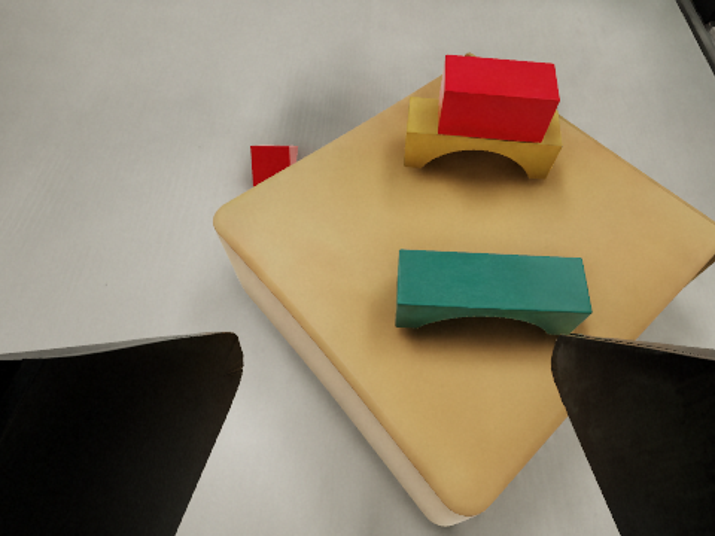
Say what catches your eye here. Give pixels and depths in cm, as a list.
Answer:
- red rectangular block (477, 84): 18.7 cm
- teal block (514, 294): 16.6 cm
- yellow arch block (419, 125): 21.1 cm

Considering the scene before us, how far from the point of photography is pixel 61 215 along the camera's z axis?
0.994 ft

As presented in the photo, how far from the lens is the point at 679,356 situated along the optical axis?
6.3 cm

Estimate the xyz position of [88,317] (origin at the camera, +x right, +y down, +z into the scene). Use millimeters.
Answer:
(-151, 28, 267)

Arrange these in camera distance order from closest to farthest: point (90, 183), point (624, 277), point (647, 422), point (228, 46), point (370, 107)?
point (647, 422) → point (624, 277) → point (90, 183) → point (370, 107) → point (228, 46)

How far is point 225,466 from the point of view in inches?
8.88

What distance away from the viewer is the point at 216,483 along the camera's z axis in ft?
0.729

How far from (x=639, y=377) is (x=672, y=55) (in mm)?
435

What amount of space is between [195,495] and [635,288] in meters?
0.229

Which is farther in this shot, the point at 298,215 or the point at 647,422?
the point at 298,215

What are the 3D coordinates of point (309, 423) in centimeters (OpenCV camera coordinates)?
(-2.4, 8.1, 23.3)

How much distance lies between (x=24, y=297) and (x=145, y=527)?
0.825 feet

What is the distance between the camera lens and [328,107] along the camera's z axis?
347mm

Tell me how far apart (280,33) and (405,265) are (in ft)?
1.017

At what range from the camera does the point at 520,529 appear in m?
0.205

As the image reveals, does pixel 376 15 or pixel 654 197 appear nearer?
pixel 654 197

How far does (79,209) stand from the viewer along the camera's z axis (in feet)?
1.001

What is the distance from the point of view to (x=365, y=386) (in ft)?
0.580
